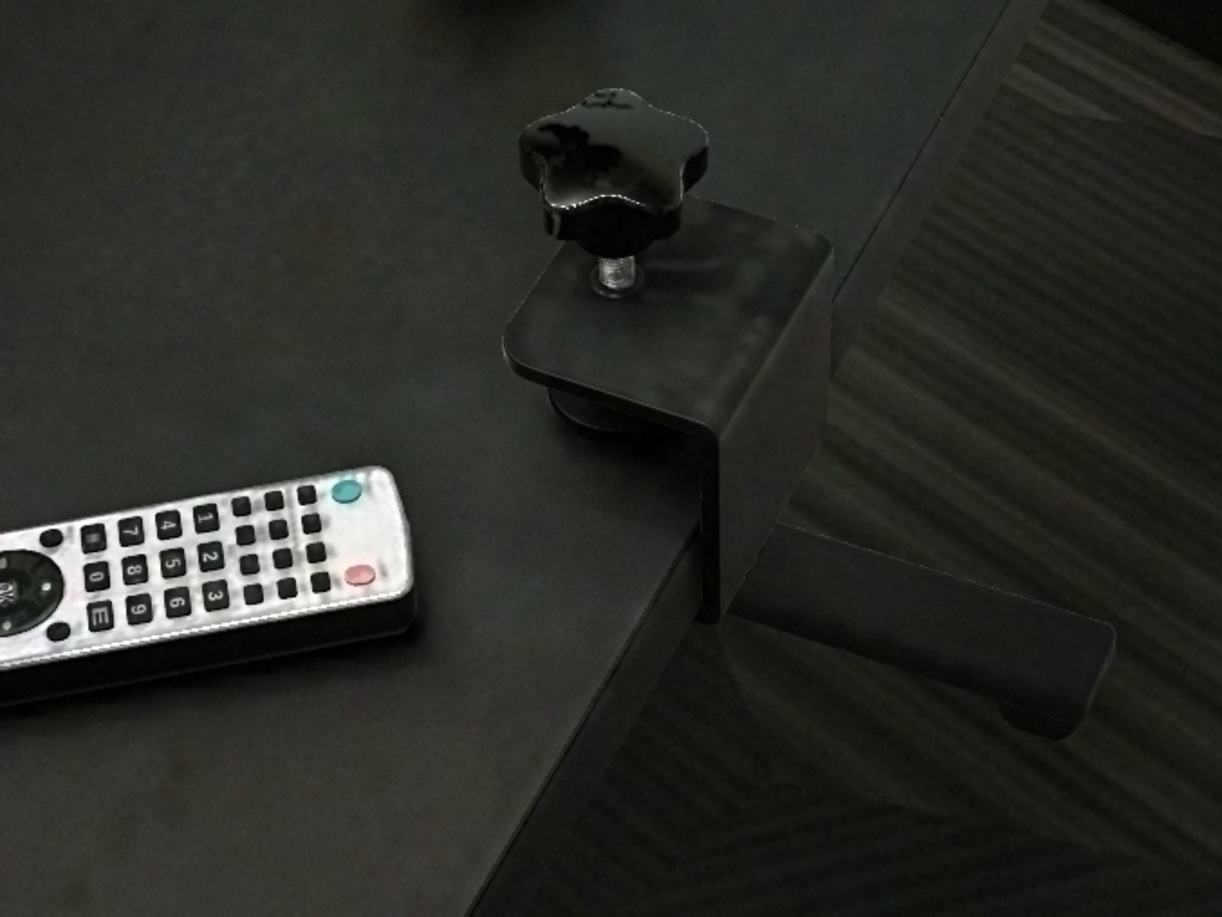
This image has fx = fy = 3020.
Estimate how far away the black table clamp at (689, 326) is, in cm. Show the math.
Physical size ~ 8.7 cm
Edges: (559, 421), (817, 233)
Size in the image = sqrt((817 - 559)**2 + (421 - 233)**2) = 319 px
Depth = focal length * physical size / size in the image = 3020 * 8.7 / 319 = 82.4 cm
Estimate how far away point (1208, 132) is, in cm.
216.3
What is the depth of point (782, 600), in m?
1.792
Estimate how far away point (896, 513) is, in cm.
193.1
